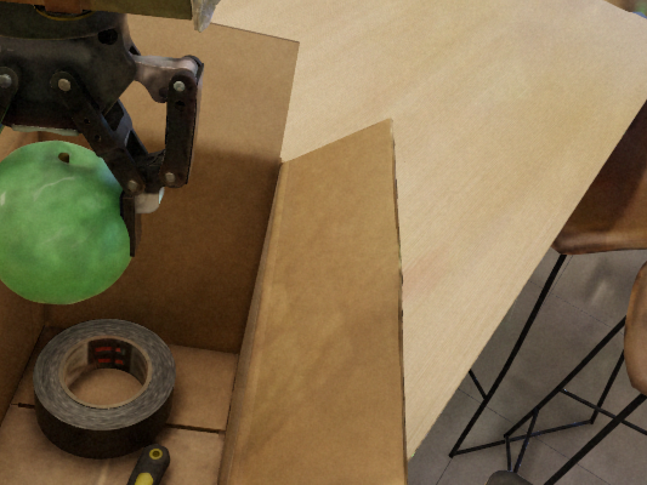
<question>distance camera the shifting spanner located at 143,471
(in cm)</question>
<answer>It's roughly 66.2 centimeters from the lens.</answer>
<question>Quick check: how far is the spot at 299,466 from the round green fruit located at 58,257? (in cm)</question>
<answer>Around 16.3 centimeters, point to point.</answer>
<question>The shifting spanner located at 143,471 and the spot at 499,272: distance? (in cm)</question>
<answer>Somewhere around 54.5 centimeters.</answer>
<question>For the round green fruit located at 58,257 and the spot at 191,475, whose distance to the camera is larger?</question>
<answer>I think the spot at 191,475.</answer>
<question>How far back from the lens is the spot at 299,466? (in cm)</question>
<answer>Somewhere near 39.5 centimeters.</answer>
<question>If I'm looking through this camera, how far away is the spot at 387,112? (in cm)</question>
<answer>Estimated at 123.6 centimeters.</answer>
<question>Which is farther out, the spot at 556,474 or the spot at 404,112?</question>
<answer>That would be the spot at 556,474.</answer>
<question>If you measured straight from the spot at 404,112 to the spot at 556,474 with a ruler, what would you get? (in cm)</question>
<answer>approx 78.6 centimeters</answer>
